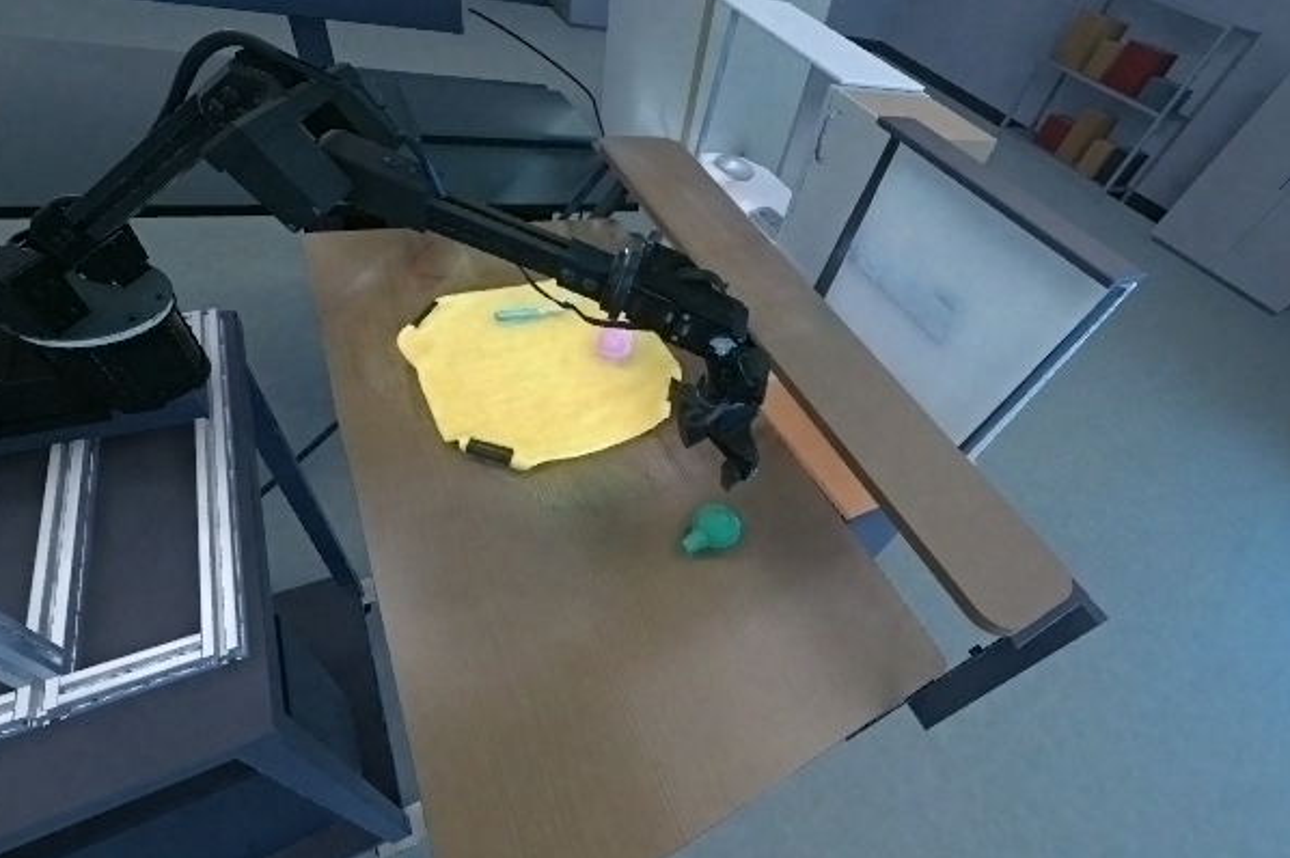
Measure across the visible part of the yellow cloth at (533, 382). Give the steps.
Real span ~ 29.9 cm
Opposite edges: (400, 332), (651, 427)
Apparent span = sqrt((651 - 400)**2 + (427 - 332)**2) = 268 px
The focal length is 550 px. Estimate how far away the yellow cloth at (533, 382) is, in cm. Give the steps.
Depth = focal length * real span / apparent span = 550 * 29.9 / 268 = 61.4 cm
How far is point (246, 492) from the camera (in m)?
0.474
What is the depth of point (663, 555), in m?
0.529
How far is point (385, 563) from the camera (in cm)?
46.3
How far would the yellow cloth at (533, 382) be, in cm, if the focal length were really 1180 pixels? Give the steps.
Depth = focal length * real span / apparent span = 1180 * 29.9 / 268 = 131.6 cm
